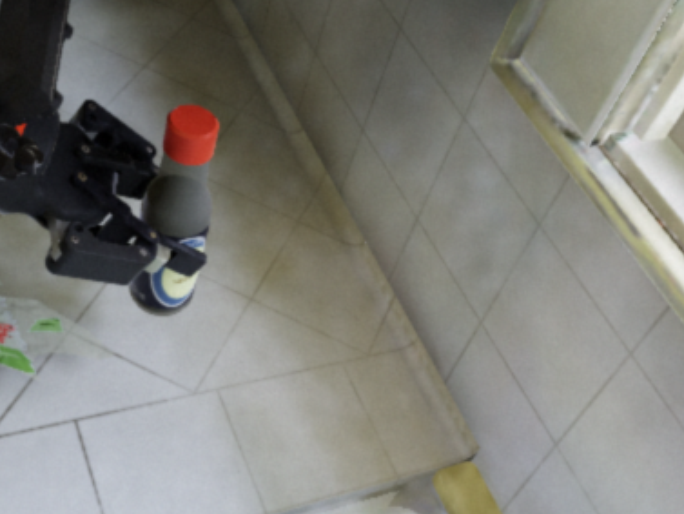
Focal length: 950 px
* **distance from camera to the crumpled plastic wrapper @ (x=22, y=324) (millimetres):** 706
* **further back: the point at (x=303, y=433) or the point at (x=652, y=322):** point at (x=303, y=433)
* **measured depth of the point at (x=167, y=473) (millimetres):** 675
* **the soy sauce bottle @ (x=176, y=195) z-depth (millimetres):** 601
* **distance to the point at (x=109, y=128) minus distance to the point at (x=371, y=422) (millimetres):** -109
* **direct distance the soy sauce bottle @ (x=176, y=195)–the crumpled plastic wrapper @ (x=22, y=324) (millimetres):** 192
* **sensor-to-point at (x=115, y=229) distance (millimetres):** 600
